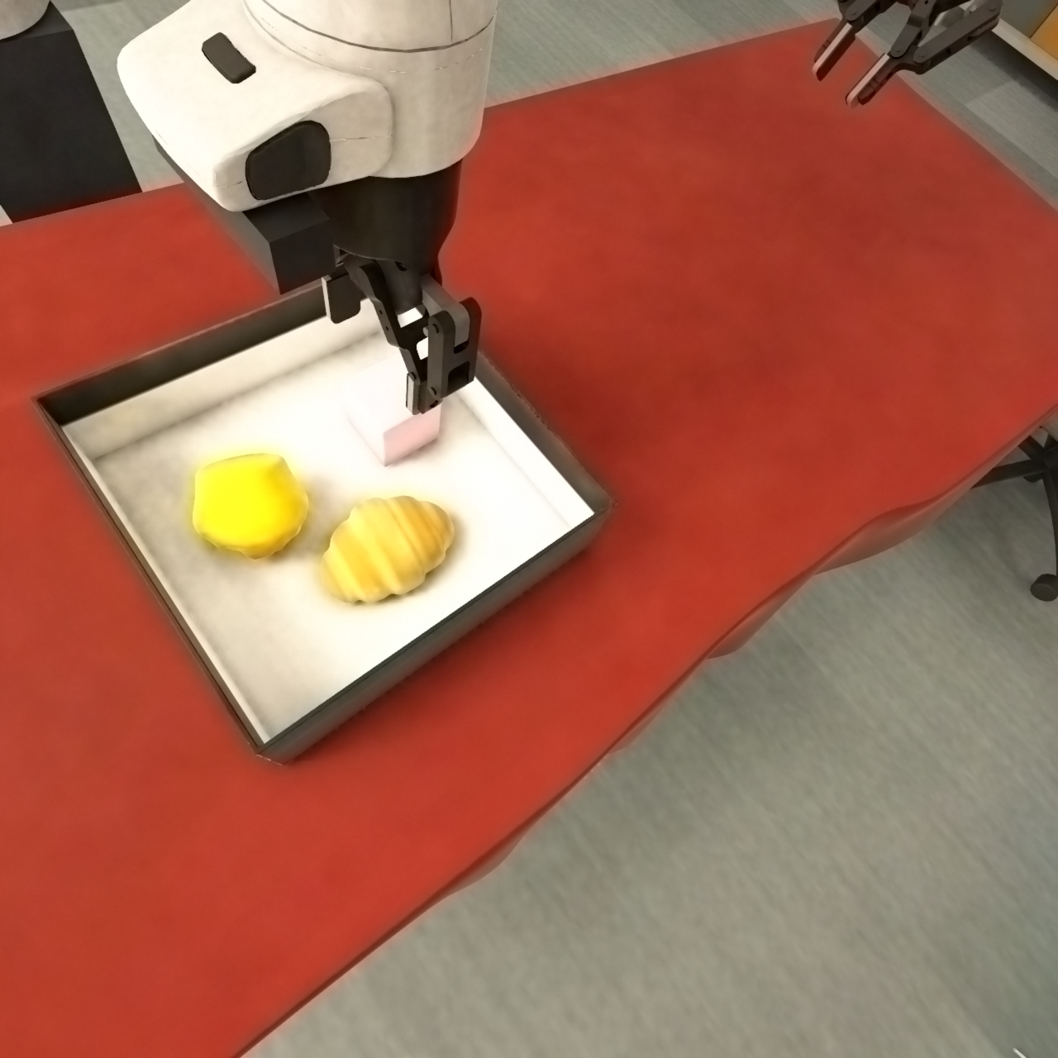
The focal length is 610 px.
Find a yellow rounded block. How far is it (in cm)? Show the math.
Location: (259, 526)
Edge pixels: (250, 453), (250, 557)
Apparent size = 557 - 453 = 104 px
Actual size ≈ 6.7 cm
Depth = focal length · actual size / apparent size = 610 · 6.7 / 104 = 39.3 cm
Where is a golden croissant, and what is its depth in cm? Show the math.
Location: (369, 555)
Edge pixels: (337, 598), (429, 501)
Apparent size = √((429 - 337)² + (598 - 501)²) = 134 px
Actual size ≈ 8.9 cm
Depth = focal length · actual size / apparent size = 610 · 8.9 / 134 = 40.5 cm
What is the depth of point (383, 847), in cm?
35.9
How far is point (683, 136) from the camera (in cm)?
69.6
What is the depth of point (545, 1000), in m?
0.972
